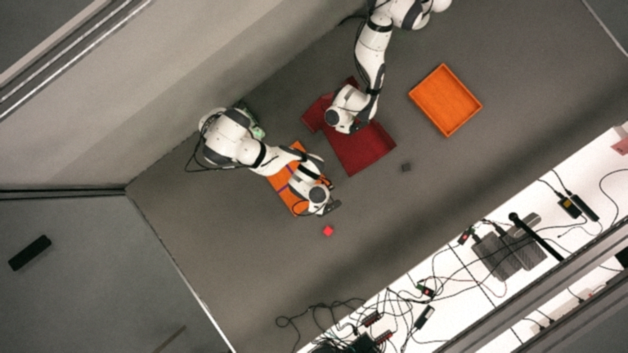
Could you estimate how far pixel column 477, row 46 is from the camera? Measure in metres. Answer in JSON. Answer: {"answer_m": 2.23}
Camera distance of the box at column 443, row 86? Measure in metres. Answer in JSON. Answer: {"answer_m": 2.24}
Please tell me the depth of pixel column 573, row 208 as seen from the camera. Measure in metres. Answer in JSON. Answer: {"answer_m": 2.16}
